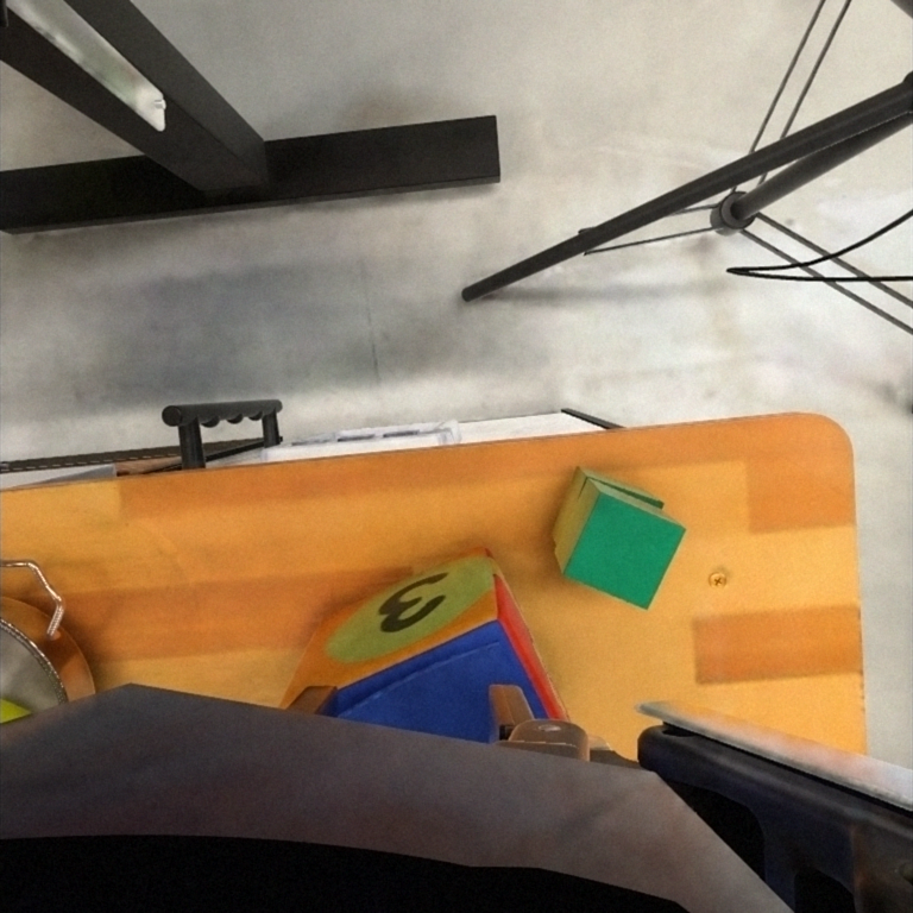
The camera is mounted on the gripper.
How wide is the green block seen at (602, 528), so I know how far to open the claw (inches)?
1.5
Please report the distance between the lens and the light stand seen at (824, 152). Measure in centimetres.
51.6
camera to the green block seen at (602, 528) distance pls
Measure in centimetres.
21.2
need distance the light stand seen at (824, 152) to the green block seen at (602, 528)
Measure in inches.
18.1
